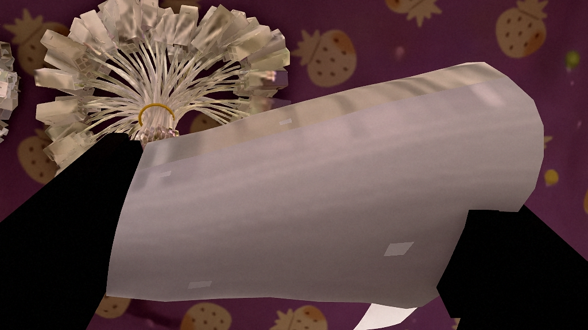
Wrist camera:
What is the direct line distance between point [584, 321] and the rolled white paper seen at [256, 184]?
[a] 3.7cm [b] 1.9cm
[a]
What's the distance to the rolled white paper seen at [256, 184] from the camera position?
[a] 5.0cm [b] 10.6cm
[a]
In this picture, how far from the camera is point [316, 230]?
[a] 5.1cm [b] 3.6cm
[a]
Now find how far point [316, 230] is from point [50, 285].
[a] 1.9cm [b] 7.7cm [c] 4.8cm [d] 3.0cm
[d]
Find which of point [123, 158] and point [584, 321] lies farther from the camera.
[a] point [584, 321] [b] point [123, 158]
[b]
I'd like the distance from the camera to point [50, 285].
[a] 4.1cm [b] 2.1cm [c] 14.9cm [d] 7.8cm
[a]
